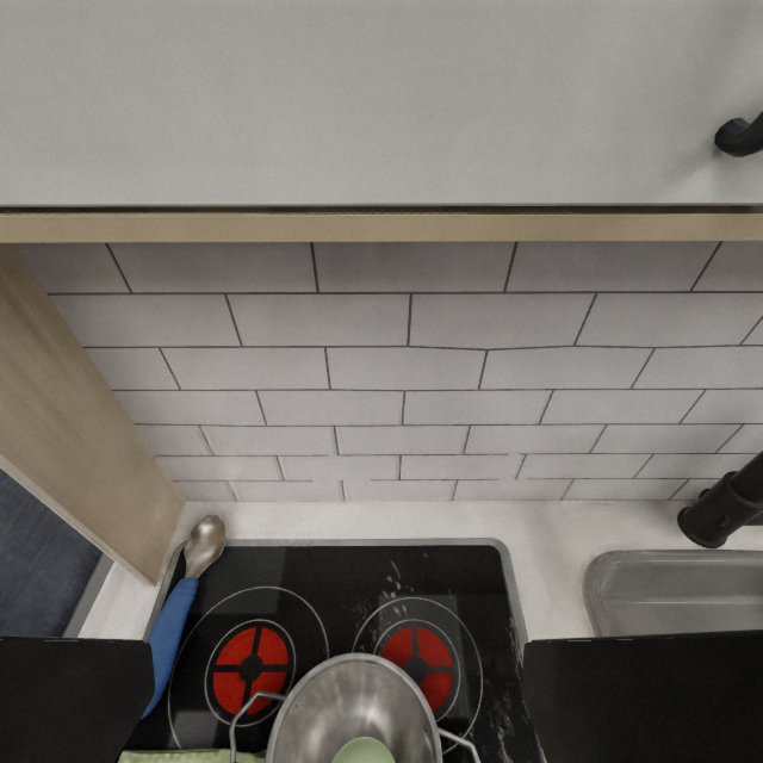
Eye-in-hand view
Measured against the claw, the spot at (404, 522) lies right.
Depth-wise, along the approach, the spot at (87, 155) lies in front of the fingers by 5.1 cm.
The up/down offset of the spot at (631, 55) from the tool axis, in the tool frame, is 13.0 cm up.
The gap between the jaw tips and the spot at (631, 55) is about 15.2 cm.
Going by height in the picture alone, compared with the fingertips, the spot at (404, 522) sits higher.
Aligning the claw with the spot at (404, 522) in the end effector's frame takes 2.9 cm to the right and 11.2 cm down.
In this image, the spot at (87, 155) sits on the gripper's left.
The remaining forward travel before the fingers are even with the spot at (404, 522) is 26.6 cm.
